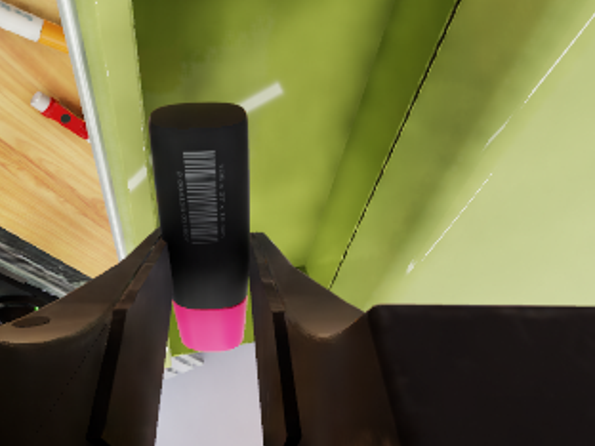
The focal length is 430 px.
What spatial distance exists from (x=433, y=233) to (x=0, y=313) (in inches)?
15.17

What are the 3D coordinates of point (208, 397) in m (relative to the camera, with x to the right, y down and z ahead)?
(-0.137, 0.255, 0.623)

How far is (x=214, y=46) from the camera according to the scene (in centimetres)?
17.8

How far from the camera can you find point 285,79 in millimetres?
202

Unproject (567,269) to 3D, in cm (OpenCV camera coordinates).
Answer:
(10.0, 1.8, 18.8)

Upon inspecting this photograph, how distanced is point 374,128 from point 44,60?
0.193 meters

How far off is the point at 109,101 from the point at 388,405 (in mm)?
117

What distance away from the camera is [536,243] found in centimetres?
16.9

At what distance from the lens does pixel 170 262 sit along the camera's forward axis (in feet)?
0.423

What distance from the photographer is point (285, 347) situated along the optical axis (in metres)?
0.077

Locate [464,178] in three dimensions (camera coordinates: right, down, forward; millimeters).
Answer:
(47, -13, 139)

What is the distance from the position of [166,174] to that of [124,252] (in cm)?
8.9

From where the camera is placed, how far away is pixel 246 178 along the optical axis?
113 millimetres

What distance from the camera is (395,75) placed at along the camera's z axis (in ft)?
0.650

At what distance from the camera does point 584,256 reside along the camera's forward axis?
7.14 inches

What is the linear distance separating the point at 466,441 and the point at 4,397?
41 millimetres

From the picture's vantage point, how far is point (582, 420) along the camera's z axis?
3.3cm

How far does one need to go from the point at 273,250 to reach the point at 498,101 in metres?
0.070
